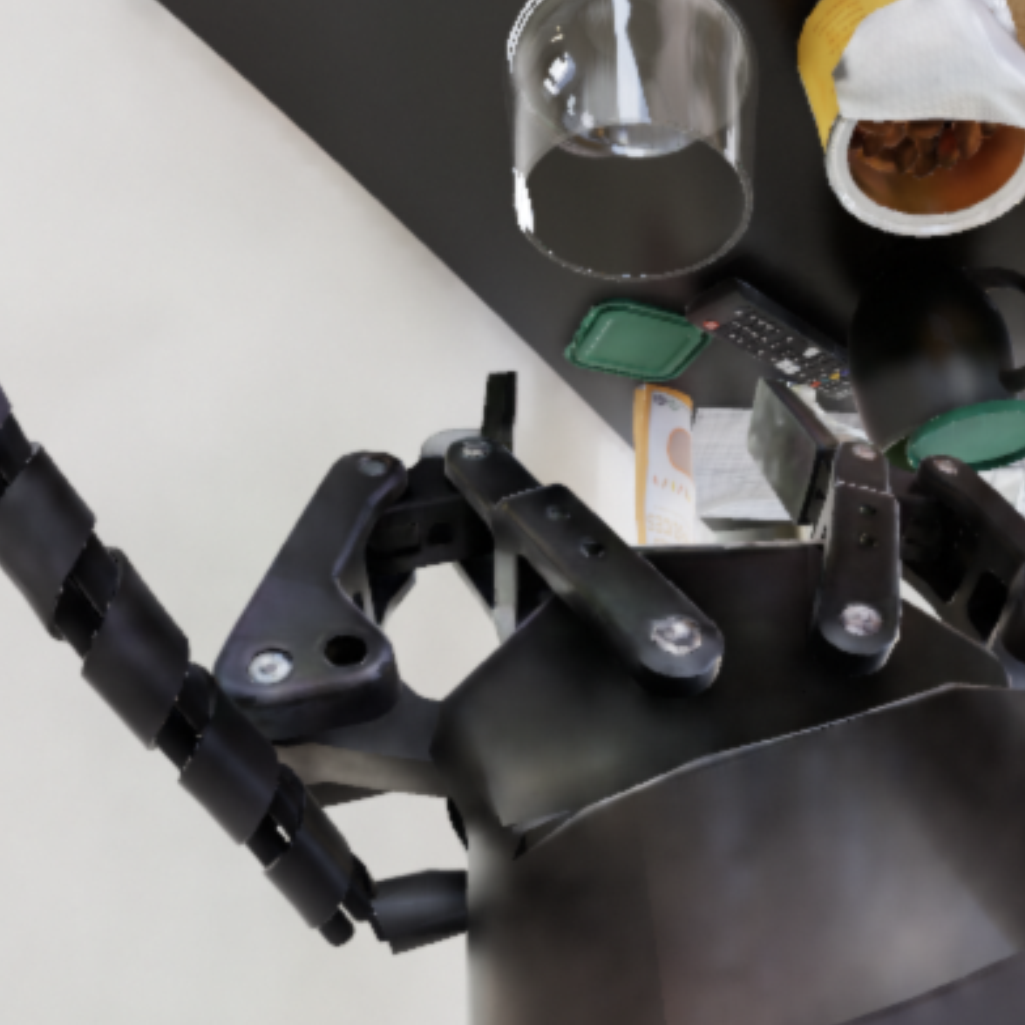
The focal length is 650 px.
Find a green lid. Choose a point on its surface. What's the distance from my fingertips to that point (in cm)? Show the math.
Where the fingertips would meet: at (634, 399), depth: about 17.1 cm
Green lid: at (655, 336), depth: about 42.9 cm
Forward = object depth - fingertip depth = 42.9 - 17.1 = 25.8 cm
Right of the fingertips: about 5.3 cm
Down from the fingertips: about -6.5 cm
Distance = sqrt(forward^2 + right^2 + down^2) = sqrt(25.8^2 + 5.3^2 + (-6.5)^2) = 27.1 cm
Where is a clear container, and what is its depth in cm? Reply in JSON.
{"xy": [597, 61], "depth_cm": 15.4}
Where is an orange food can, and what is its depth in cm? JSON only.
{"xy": [861, 64], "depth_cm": 15.2}
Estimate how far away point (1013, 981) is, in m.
0.021
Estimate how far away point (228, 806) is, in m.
0.055
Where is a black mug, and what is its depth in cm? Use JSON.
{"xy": [926, 354], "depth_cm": 29.3}
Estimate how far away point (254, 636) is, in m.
0.076
